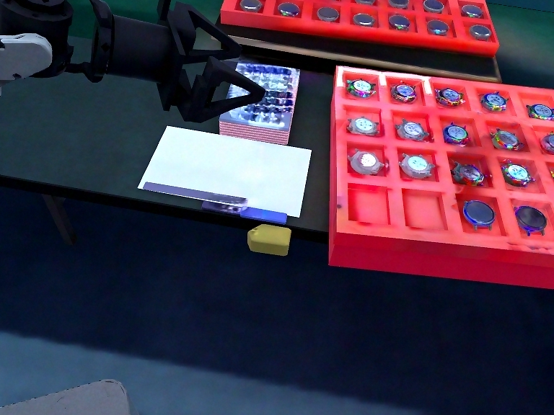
- farther one between the round watch near column 484, row 211 and the silver watch near column 454, row 96: the silver watch
- true distance point column 128, row 414 to point column 22, row 275: 70.0 cm
- sensor-to-white sheet near column 277, row 180 distance: 78.0 cm
- distance the white sheet near column 277, row 180 to the silver watch near column 454, row 96: 33.4 cm
- viewer distance to point column 510, row 91: 83.9 cm
- camera range to point column 518, row 125: 78.8 cm
- distance camera to point column 498, row 331: 150.2 cm
- Euclidean the round watch near column 484, row 211–point column 501, row 369: 97.7 cm
